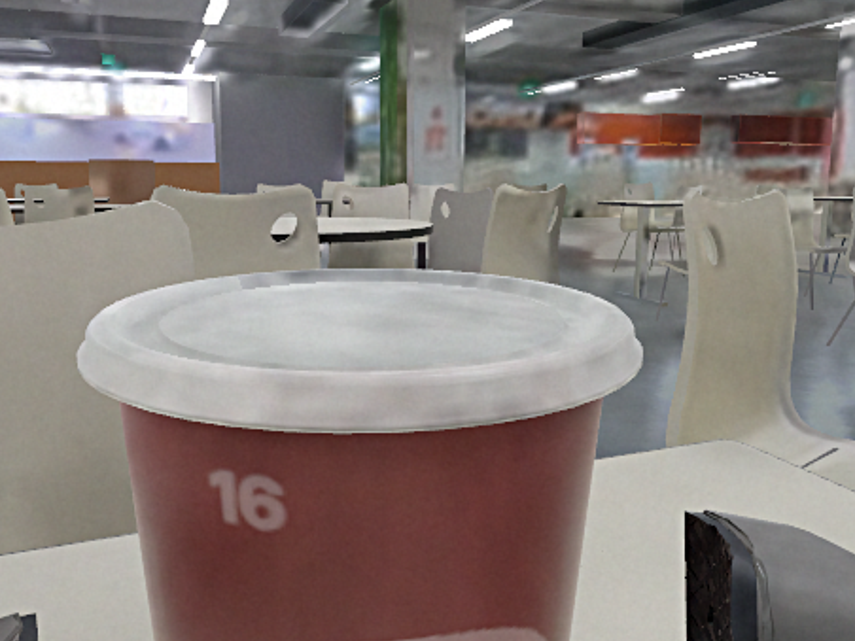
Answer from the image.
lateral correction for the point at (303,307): left
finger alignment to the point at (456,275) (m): right 0.019 and up 0.062
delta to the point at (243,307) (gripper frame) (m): left 0.023, up 0.055 and forward 0.005
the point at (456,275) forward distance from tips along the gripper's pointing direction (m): 0.036
